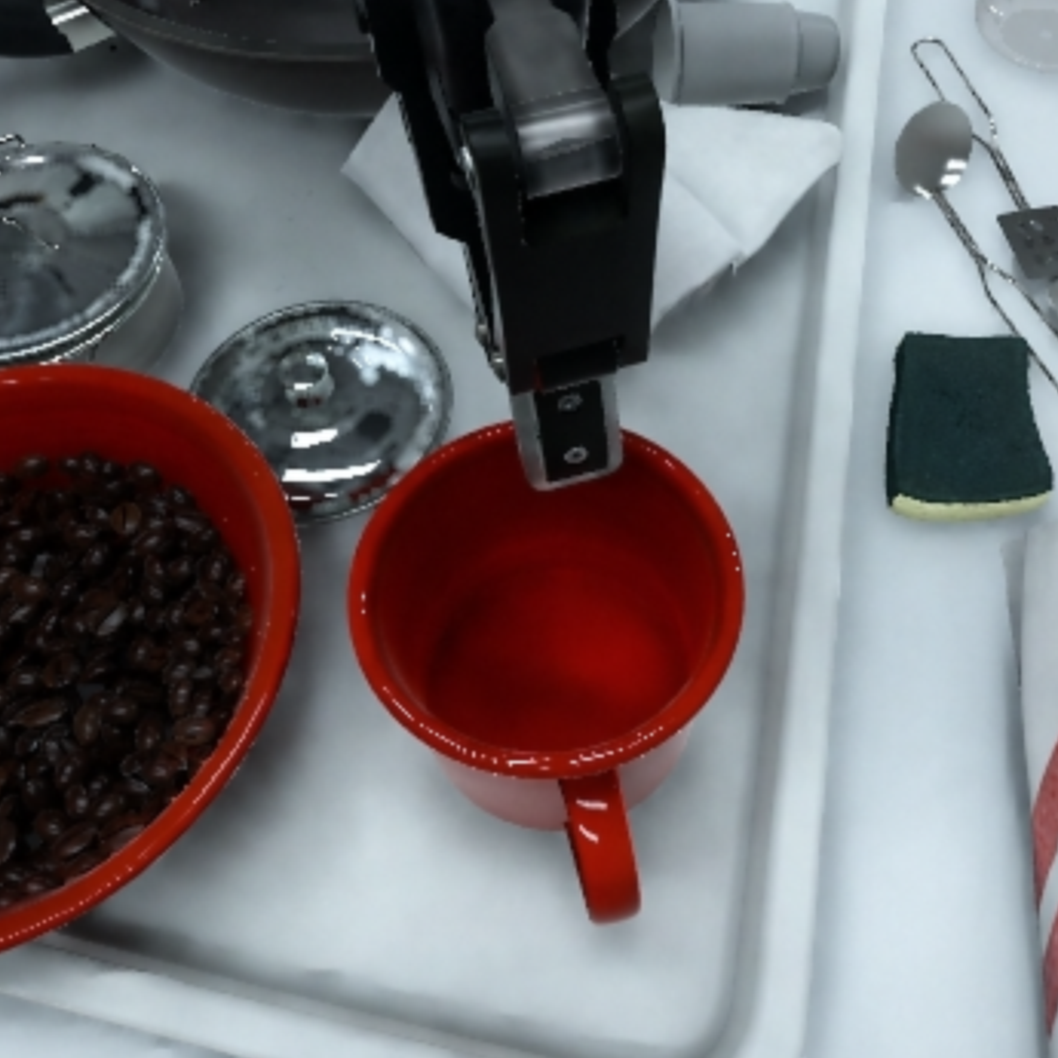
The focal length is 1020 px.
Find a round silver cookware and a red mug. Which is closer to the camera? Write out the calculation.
Round silver cookware: pixel (38, 240), depth ≈ 34.6 cm
Red mug: pixel (547, 657), depth ≈ 30.6 cm
Compare the depths: 30.6 < 34.6
Closer: red mug
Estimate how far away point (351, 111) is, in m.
0.410
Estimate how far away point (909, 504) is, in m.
0.326
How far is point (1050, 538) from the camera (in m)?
0.299
